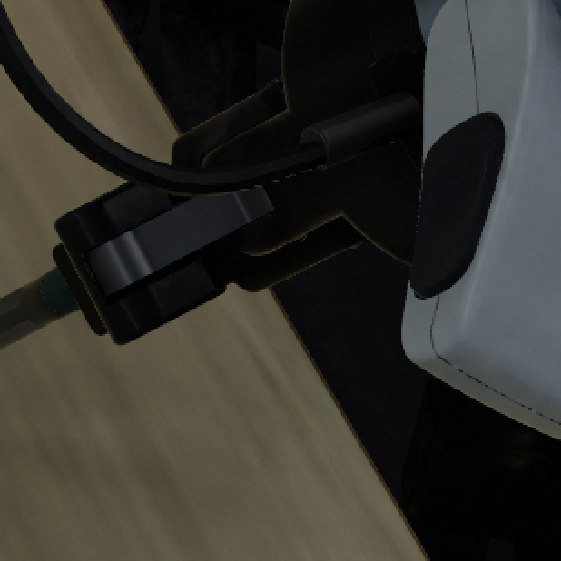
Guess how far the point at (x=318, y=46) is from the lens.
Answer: about 794 millimetres
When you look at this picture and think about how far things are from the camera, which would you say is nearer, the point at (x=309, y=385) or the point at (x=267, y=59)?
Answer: the point at (x=309, y=385)
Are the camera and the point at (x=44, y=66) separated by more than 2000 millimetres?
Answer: nope
